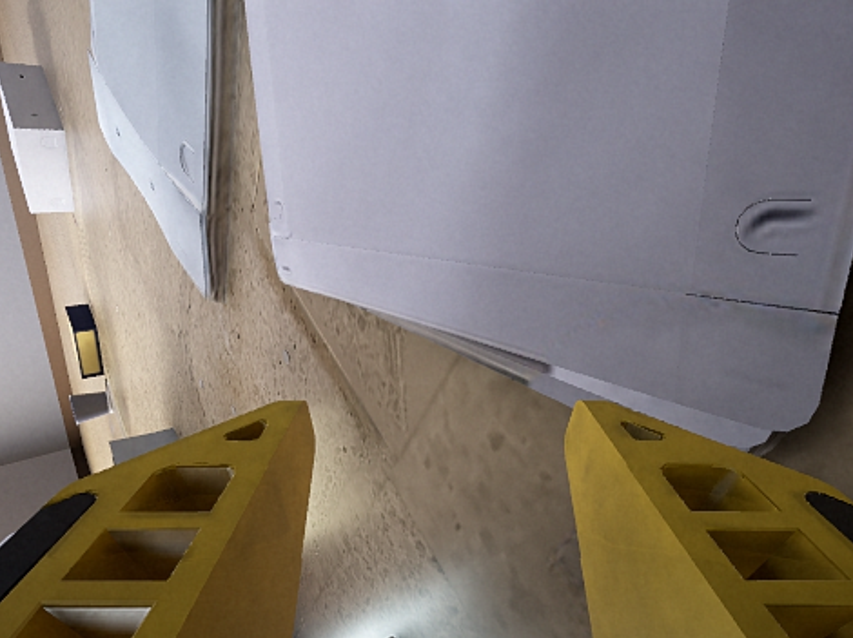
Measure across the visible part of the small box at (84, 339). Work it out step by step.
Real size ≈ 18.4 cm
Edges: (78, 304), (92, 376)
Size in pixels = √((92 - 78)² + (376 - 304)²) = 73 px
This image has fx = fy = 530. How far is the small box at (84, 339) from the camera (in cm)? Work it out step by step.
Depth = focal length · real size / size in pixels = 530 · 18.4 / 73 = 133.6 cm
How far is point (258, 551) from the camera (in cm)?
7.0
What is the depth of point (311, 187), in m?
0.23
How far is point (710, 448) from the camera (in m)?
0.08
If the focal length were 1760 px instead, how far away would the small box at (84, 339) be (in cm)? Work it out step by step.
Depth = focal length · real size / size in pixels = 1760 · 18.4 / 73 = 443.6 cm
